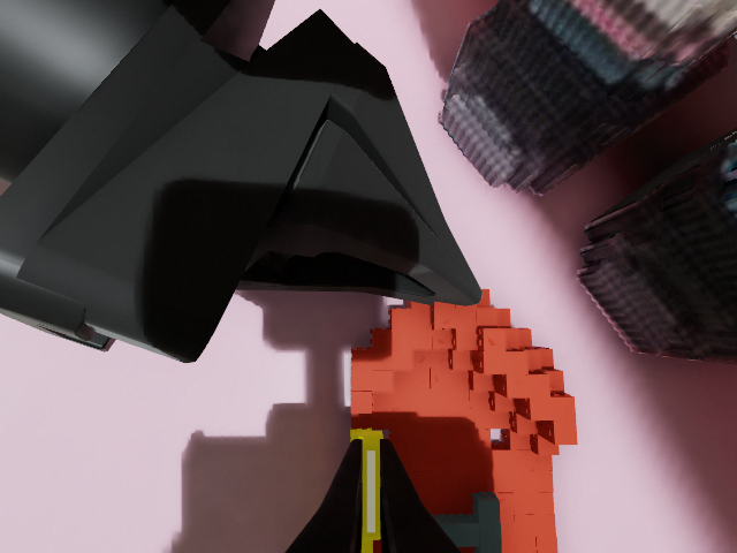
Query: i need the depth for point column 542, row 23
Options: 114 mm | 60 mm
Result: 114 mm
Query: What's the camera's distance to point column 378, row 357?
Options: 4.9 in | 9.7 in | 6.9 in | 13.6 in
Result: 4.9 in
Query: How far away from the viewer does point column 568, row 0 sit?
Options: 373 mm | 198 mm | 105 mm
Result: 105 mm
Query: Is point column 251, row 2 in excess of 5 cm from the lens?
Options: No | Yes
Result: Yes
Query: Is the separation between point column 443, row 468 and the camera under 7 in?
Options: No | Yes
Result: Yes
